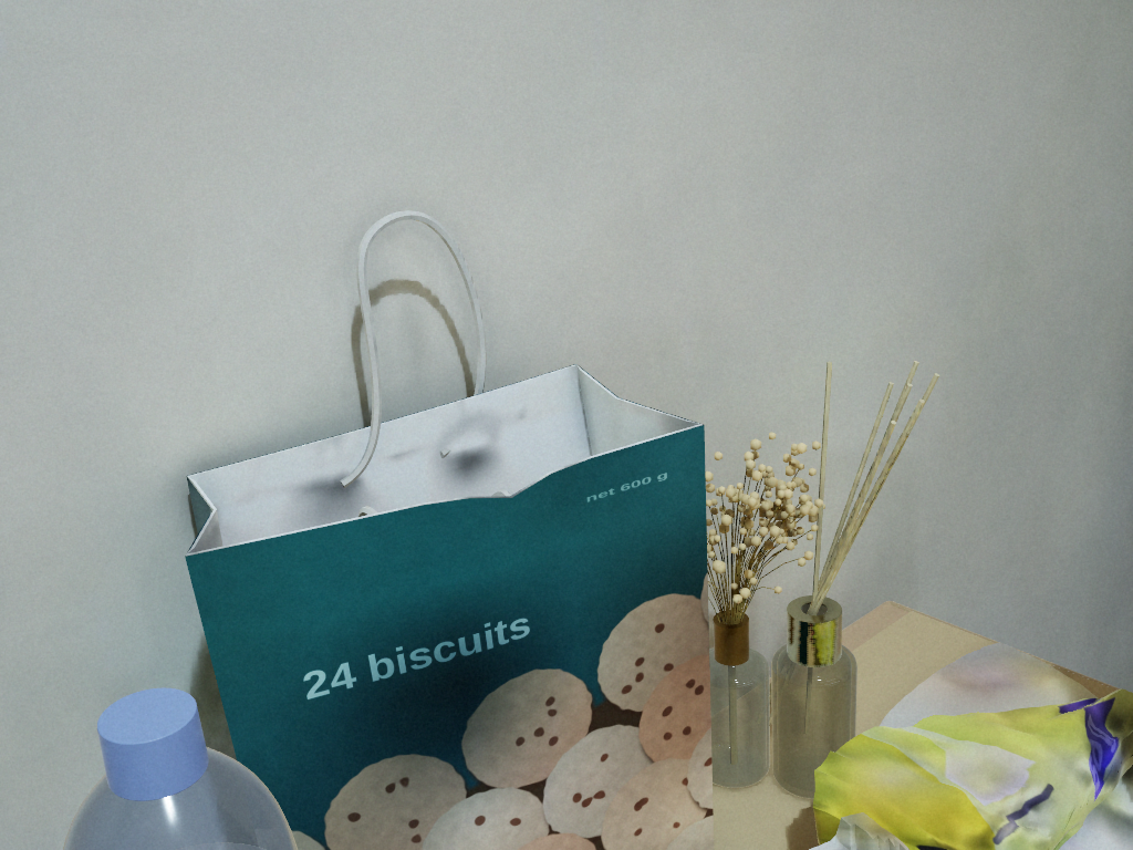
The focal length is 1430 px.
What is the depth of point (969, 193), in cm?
100.4
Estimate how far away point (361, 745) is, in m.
0.59
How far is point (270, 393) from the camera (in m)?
0.64
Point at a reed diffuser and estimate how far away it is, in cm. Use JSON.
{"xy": [831, 674], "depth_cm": 77.3}
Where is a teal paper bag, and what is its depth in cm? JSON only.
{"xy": [546, 545], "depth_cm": 60.3}
